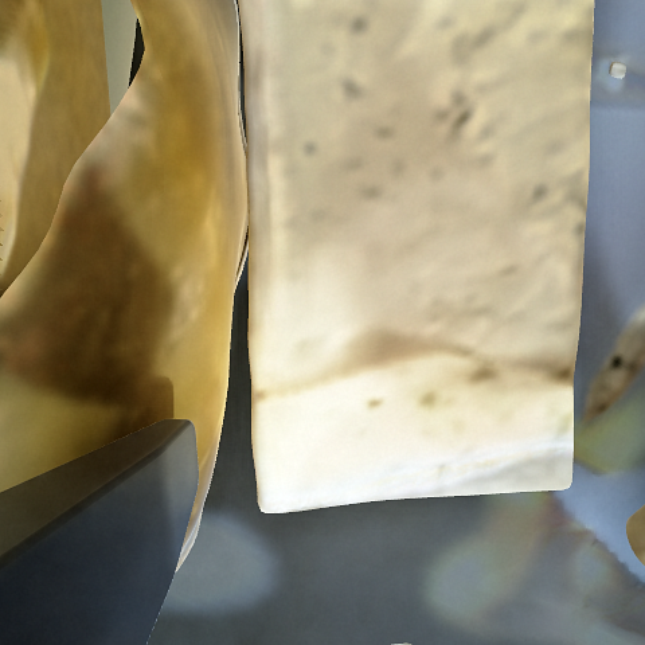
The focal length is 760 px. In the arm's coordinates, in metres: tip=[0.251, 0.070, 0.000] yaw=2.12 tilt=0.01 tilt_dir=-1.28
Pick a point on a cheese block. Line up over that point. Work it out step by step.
Cheese block: at (436, 153)
Where the gripper would land: (432, 404)
Offset right in the picture ~ 0.000 m
Offset up in the picture ~ 0.040 m
Picture right, in the arm's axes = (cos(yaw), sin(yaw)) = (cos(2.12), sin(2.12)) = (-0.522, 0.853)
Picture up, in the arm's axes = (-sin(yaw), cos(yaw)) = (-0.853, -0.522)
Move = offset right * picture right + offset up * picture up = 0.000 * (-0.522, 0.853) + 0.040 * (-0.853, -0.522) = (-0.034, -0.021) m
Goal = tip + move = (0.251, 0.070) + (-0.034, -0.021) = (0.217, 0.049) m
Distance to move = sqrt((-0.034)**2 + (-0.021)**2) = 0.040 m
Already lined up (within 0.02 m)? 0.040 >= 0.02, so no
